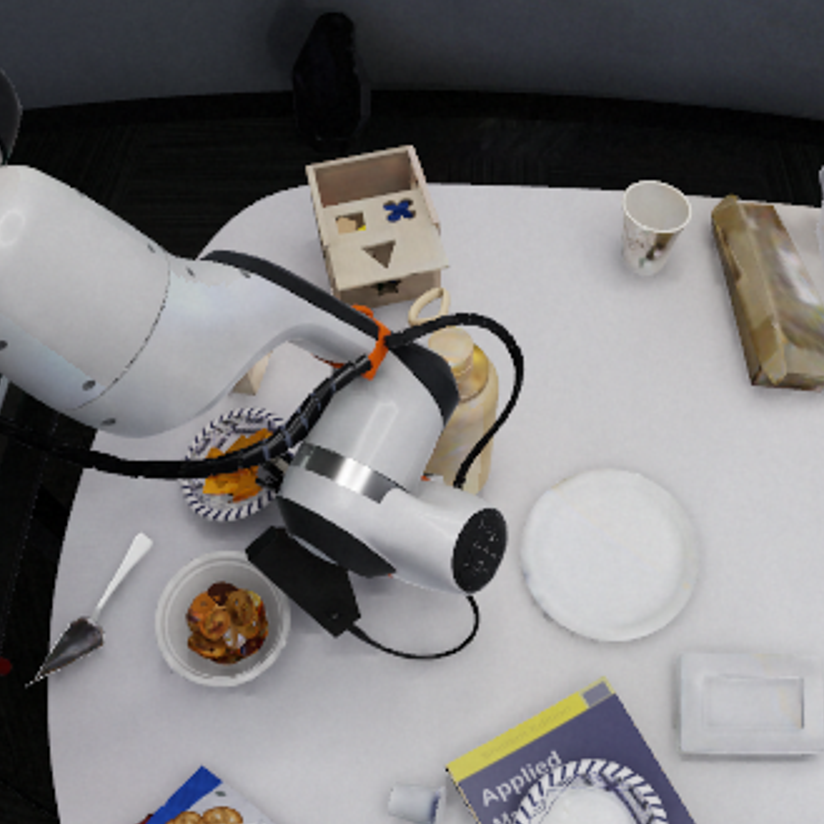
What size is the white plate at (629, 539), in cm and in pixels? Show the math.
True size ≈ 20.1 cm
Opposite edges: (521, 554), (698, 554)
Apparent size = 698 − 521 = 177 px
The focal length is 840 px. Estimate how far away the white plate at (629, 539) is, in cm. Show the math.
Depth = focal length × true size / apparent size = 840 × 20.1 / 177 = 95.4 cm
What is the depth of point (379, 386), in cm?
61.6
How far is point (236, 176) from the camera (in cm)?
227.5
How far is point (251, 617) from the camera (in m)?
0.853
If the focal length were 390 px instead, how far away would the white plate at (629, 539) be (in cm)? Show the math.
Depth = focal length × true size / apparent size = 390 × 20.1 / 177 = 44.3 cm
